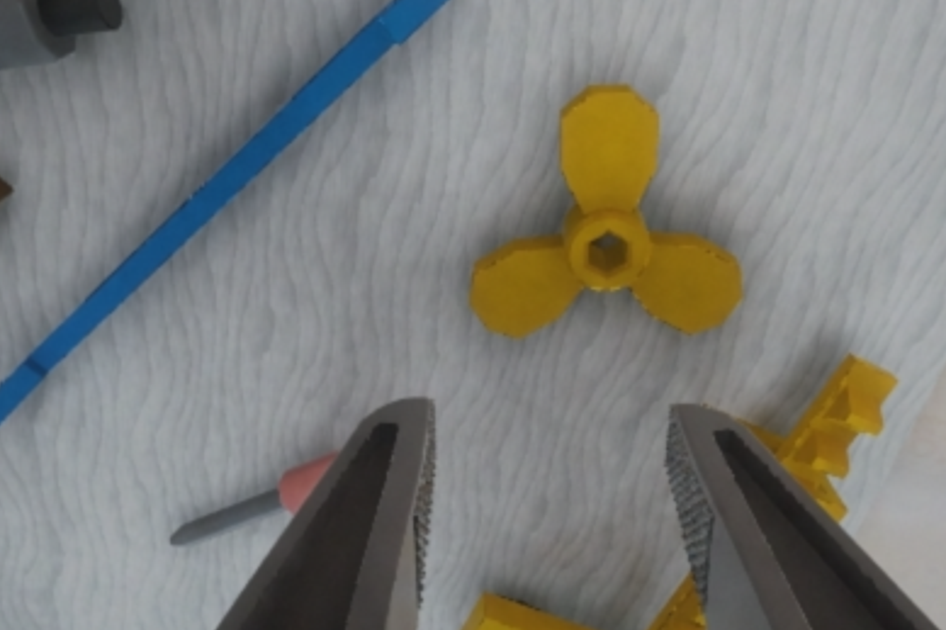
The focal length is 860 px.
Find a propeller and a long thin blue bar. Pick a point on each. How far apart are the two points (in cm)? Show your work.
Propeller: at (516, 302), depth ≈ 19.9 cm
Long thin blue bar: at (178, 227), depth ≈ 19.3 cm
Difference in the image plane ≈ 7.8 cm
Depth difference = 19.9 - 19.3 = 0.6 cm
Total distance = √(difference in the image plane² + depth difference²) = √(7.8² + 0.6²) = 7.8 cm
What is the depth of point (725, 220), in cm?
19.8
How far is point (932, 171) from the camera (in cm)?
19.1
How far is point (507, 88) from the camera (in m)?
0.183
